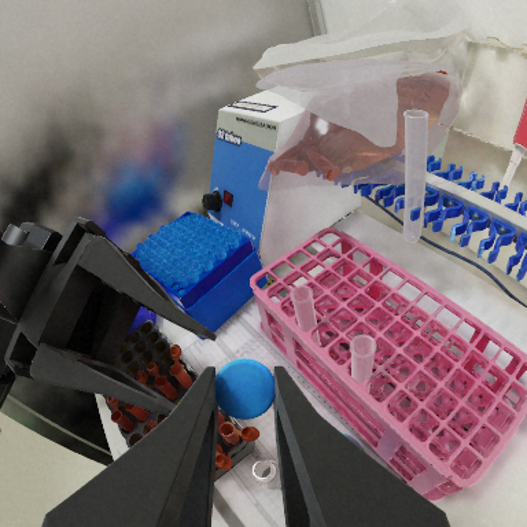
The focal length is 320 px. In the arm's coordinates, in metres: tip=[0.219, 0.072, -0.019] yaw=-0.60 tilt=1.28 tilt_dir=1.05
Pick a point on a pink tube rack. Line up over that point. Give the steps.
Pink tube rack: pixel (372, 422)
Going straight down, the gripper lands at: (260, 403)
Error right in the image ≈ 0.056 m
Error up in the image ≈ 0.017 m, after correcting for the viewing angle (in raw pixels, the point is below the landing spot)
Image right, in the arm's axes = (cos(yaw), sin(yaw)) = (cos(-0.60), sin(-0.60)) = (0.825, -0.565)
Image up, in the arm's axes = (-sin(yaw), cos(yaw)) = (0.565, 0.825)
Move = error right × image right + error up × image up = 0.056 × (0.825, -0.565) + 0.017 × (0.565, 0.825) = (0.056, -0.018) m
Target = tip + move = (0.219, 0.072) + (0.056, -0.018) = (0.275, 0.054) m
Length of the move = √(0.056² + (-0.018)²) = 0.059 m
Lined up before the move (within 0.02 m)? 0.059 ≥ 0.02, so no
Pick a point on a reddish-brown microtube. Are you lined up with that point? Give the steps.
Reddish-brown microtube: pixel (154, 367)
Going straight down, the gripper lands at: (260, 403)
Error right in the image ≈ -0.119 m
Error up in the image ≈ 0.084 m
Image right, in the arm's axes = (cos(yaw), sin(yaw)) = (cos(-0.60), sin(-0.60)) = (0.825, -0.565)
Image up, in the arm's axes = (-sin(yaw), cos(yaw)) = (0.565, 0.825)
Move = error right × image right + error up × image up = -0.119 × (0.825, -0.565) + 0.084 × (0.565, 0.825) = (-0.051, 0.137) m
Target = tip + move = (0.219, 0.072) + (-0.051, 0.137) = (0.168, 0.209) m
Length of the move = √((-0.051)² + 0.137²) = 0.146 m
Lined up (within 0.02 m)? 0.146 ≥ 0.02, so no
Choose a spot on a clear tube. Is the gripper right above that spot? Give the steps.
Clear tube: pixel (415, 170)
Going straight down, the gripper lands at: (260, 403)
Error right in the image ≈ 0.116 m
Error up in the image ≈ 0.131 m
Image right, in the arm's axes = (cos(yaw), sin(yaw)) = (cos(-0.60), sin(-0.60)) = (0.825, -0.565)
Image up, in the arm's axes = (-sin(yaw), cos(yaw)) = (0.565, 0.825)
Move = error right × image right + error up × image up = 0.116 × (0.825, -0.565) + 0.131 × (0.565, 0.825) = (0.170, 0.043) m
Target = tip + move = (0.219, 0.072) + (0.170, 0.043) = (0.389, 0.115) m
Length of the move = √(0.170² + 0.043²) = 0.175 m
Lined up (within 0.02 m)? 0.175 ≥ 0.02, so no
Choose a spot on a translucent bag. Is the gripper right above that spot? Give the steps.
Translucent bag: pixel (372, 67)
Going straight down, the gripper lands at: (260, 403)
Error right in the image ≈ 0.117 m
Error up in the image ≈ 0.211 m
Image right, in the arm's axes = (cos(yaw), sin(yaw)) = (cos(-0.60), sin(-0.60)) = (0.825, -0.565)
Image up, in the arm's axes = (-sin(yaw), cos(yaw)) = (0.565, 0.825)
Move = error right × image right + error up × image up = 0.117 × (0.825, -0.565) + 0.211 × (0.565, 0.825) = (0.216, 0.108) m
Target = tip + move = (0.219, 0.072) + (0.216, 0.108) = (0.435, 0.180) m
Length of the move = √(0.216² + 0.108²) = 0.241 m
Lined up (within 0.02 m)? 0.241 ≥ 0.02, so no
